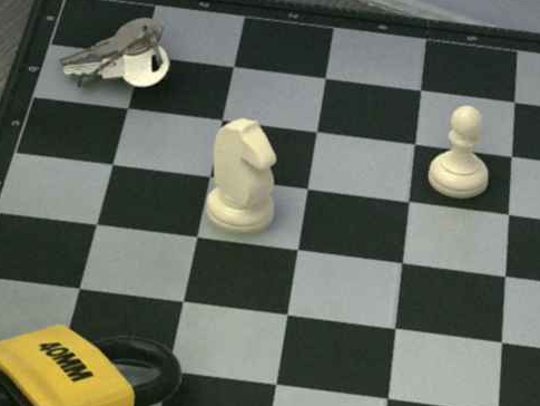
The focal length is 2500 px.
From where the camera stands, is the yellow padlock seen at (x=20, y=383) or the silver keys seen at (x=136, y=56) closer?
(A) the silver keys
(B) the yellow padlock
(B) the yellow padlock
Kindly provide the distance between the yellow padlock seen at (x=20, y=383) and the silver keys seen at (x=136, y=56).
(A) 101 mm
(B) 213 mm
(B) 213 mm
From this vantage point, how far off is the spot at pixel (x=282, y=1)?
(A) 992 mm
(B) 2704 mm
(C) 1638 mm
(D) 601 mm
(A) 992 mm
What's the camera depth reading for the spot at pixel (x=80, y=251)?
(A) 1874 mm
(B) 857 mm
(B) 857 mm
which one closer to camera, the spot at pixel (x=11, y=353) or the spot at pixel (x=298, y=107)?
(A) the spot at pixel (x=298, y=107)
(B) the spot at pixel (x=11, y=353)
(B) the spot at pixel (x=11, y=353)
